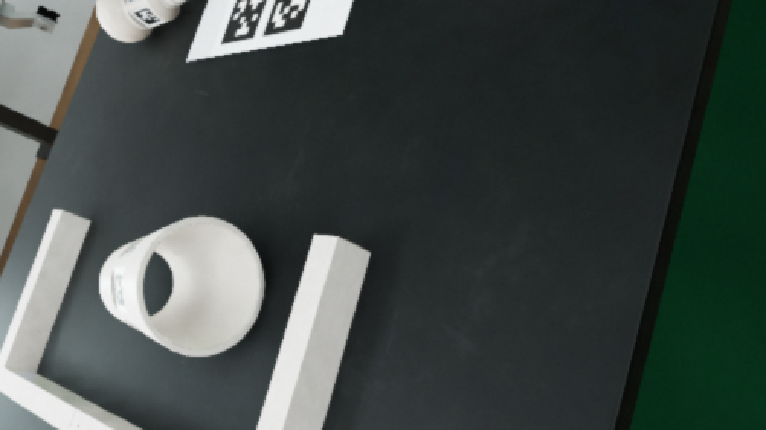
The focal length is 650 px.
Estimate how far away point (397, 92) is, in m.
0.41
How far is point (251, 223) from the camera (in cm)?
46.5
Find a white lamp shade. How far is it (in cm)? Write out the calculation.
Location: (212, 276)
Edge pixels: (122, 321), (259, 259)
Span in the image = √((259 − 122)² + (321 − 259)²) = 150 px
Physical span ≈ 9.7 cm
Depth = focal length × physical span ÷ span in the image = 650 × 9.7 ÷ 150 = 42.0 cm
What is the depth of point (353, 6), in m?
0.47
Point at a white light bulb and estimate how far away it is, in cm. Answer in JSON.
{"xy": [142, 11], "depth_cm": 63.1}
